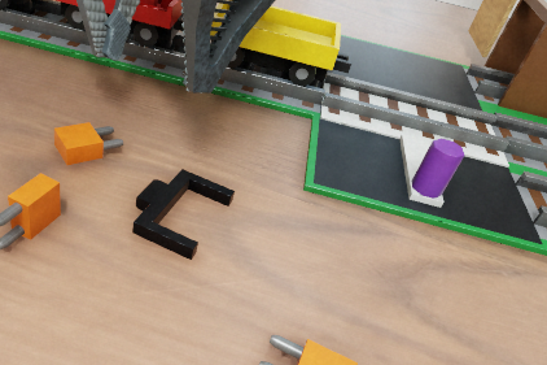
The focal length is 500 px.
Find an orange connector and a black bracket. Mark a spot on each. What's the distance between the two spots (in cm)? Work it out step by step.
Orange connector: at (35, 208), depth ≈ 23.5 cm
Black bracket: at (158, 204), depth ≈ 26.5 cm
Offset in the image plane ≈ 5.4 cm
Depth offset = 26.5 - 23.5 = 3.0 cm
Distance = sqrt(offset in the image plane^2 + depth offset^2) = sqrt(5.4^2 + 3.0^2) = 6.2 cm
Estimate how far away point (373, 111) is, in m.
0.379
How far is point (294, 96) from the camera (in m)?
0.391
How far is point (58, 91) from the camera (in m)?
0.353
